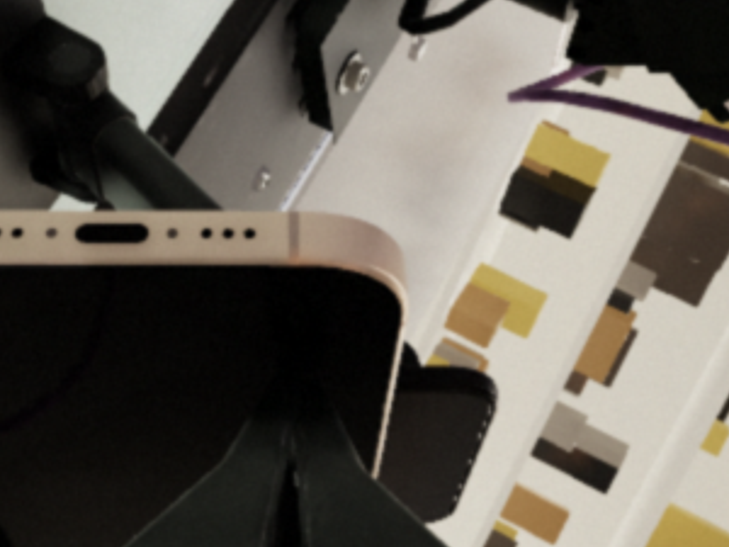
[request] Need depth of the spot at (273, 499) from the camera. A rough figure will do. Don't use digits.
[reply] Ten centimetres
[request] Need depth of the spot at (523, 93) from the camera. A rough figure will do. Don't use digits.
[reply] Forty-nine centimetres
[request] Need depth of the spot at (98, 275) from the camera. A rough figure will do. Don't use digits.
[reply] Thirteen centimetres
